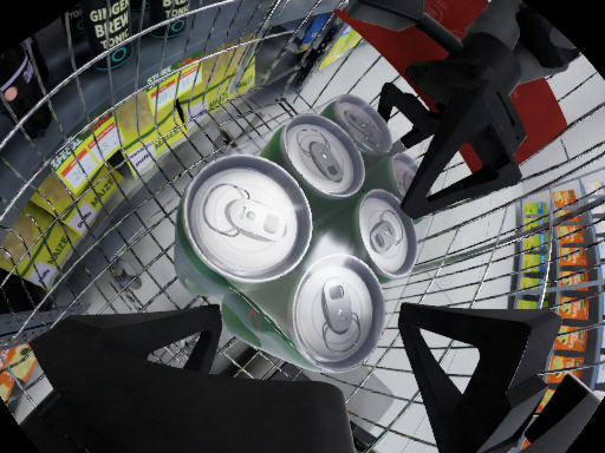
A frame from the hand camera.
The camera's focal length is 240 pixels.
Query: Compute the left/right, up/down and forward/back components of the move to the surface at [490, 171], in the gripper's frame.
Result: 10.8 centimetres right, 7.7 centimetres up, 1.1 centimetres forward
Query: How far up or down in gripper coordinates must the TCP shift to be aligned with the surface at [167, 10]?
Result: 30.3 centimetres up
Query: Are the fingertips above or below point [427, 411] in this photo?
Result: above
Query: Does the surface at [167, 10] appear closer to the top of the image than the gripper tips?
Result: yes
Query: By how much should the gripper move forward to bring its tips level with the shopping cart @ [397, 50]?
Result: 12.3 centimetres
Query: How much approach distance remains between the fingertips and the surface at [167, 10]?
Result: 11.7 centimetres
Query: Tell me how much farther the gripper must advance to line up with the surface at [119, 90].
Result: 11.7 centimetres
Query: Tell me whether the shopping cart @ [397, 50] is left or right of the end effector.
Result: right
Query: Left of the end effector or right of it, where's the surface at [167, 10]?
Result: left
